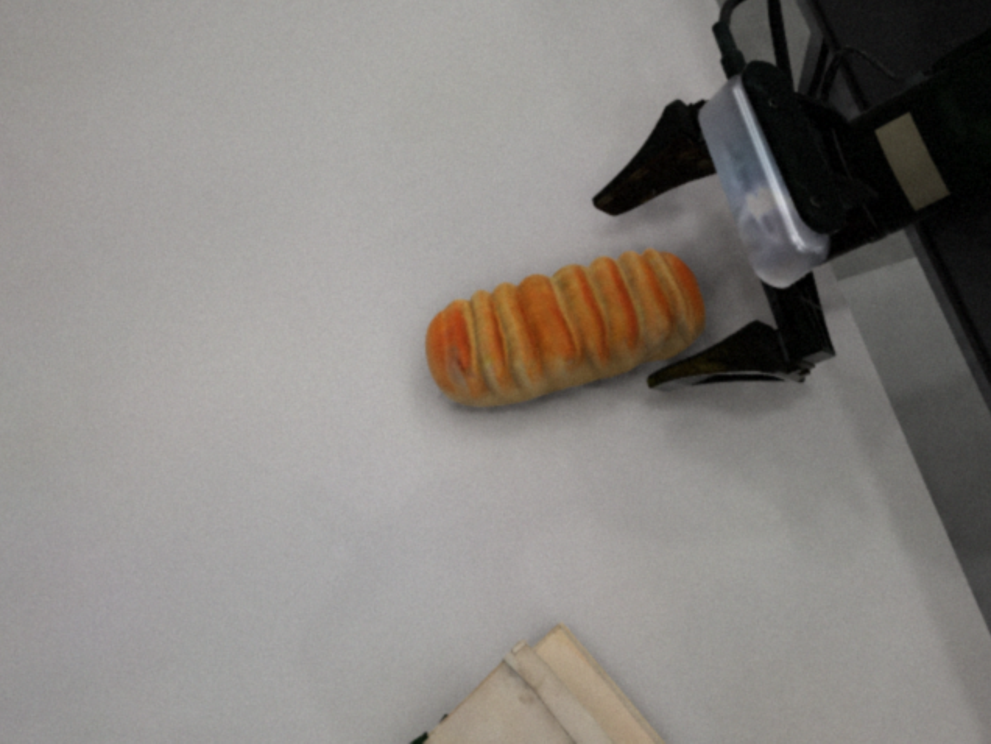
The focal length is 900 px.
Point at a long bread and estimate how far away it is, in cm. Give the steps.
Location: (589, 303)
Edge pixels: (428, 365), (699, 290)
Size in pixels = sqrt((699 - 428)**2 + (365 - 290)**2) = 281 px
Physical size ~ 15.1 cm
Distance = focal length * physical size / size in pixels = 900 * 15.1 / 281 = 48.4 cm
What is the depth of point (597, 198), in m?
0.492
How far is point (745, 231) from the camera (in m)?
0.362
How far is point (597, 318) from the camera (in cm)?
47.2
